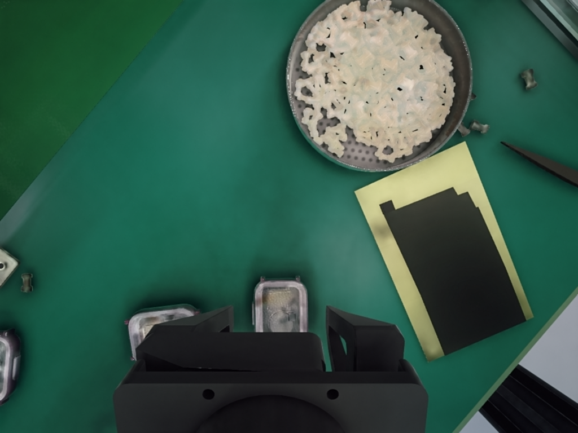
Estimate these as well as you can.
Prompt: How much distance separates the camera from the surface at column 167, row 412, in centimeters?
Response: 11 cm.

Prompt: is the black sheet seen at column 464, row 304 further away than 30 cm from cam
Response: No.

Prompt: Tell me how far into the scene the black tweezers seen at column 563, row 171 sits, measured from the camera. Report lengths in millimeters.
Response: 226 mm.

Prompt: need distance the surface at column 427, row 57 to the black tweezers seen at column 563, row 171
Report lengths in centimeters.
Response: 12 cm.

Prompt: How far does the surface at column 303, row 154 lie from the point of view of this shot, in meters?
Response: 0.23 m.

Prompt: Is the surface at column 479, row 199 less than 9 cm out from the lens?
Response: No.

